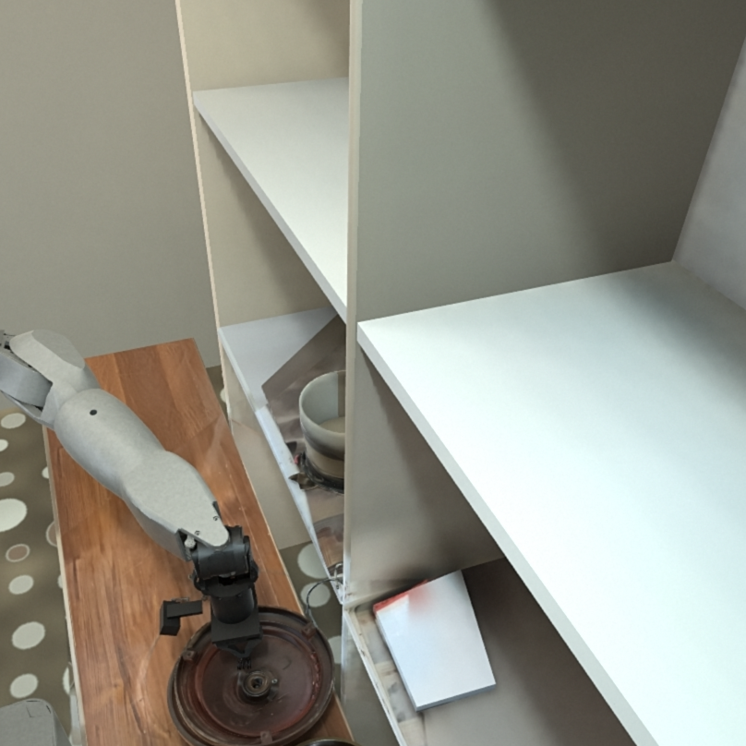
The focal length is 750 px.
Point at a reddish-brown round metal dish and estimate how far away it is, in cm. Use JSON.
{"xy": [255, 704], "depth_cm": 110.7}
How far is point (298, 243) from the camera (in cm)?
83.2
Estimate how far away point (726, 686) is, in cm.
43.0
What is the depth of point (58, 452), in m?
1.549
